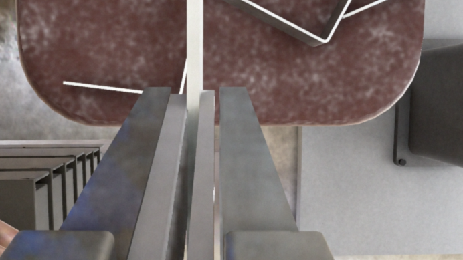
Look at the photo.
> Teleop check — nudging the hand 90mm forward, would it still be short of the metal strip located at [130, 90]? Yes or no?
yes
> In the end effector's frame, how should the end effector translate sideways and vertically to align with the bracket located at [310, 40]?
67mm to the right and 42mm down
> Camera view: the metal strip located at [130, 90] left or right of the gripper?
left
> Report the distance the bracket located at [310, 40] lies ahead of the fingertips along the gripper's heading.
about 241mm
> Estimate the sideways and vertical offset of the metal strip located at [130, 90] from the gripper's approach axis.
53mm to the left and 72mm down
